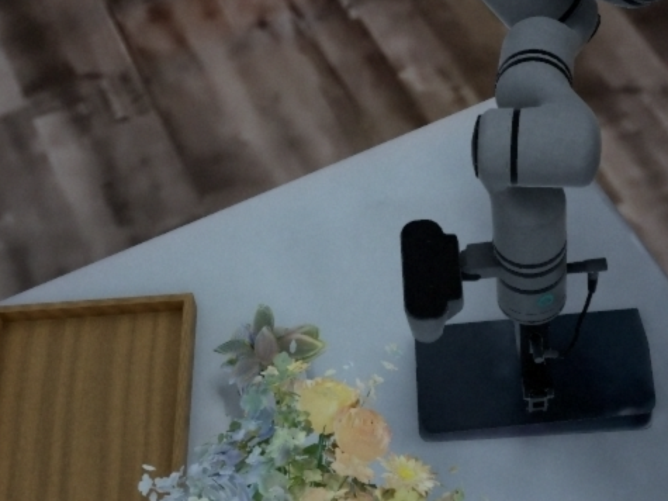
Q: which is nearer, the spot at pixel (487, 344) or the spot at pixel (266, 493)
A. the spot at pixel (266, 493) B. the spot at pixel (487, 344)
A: A.
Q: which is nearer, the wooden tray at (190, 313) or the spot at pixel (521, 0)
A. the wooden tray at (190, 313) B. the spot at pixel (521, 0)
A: B.
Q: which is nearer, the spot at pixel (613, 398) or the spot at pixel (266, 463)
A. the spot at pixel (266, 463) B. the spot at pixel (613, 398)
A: A.
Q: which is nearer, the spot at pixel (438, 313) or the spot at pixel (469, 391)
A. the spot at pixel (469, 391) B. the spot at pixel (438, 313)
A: B.
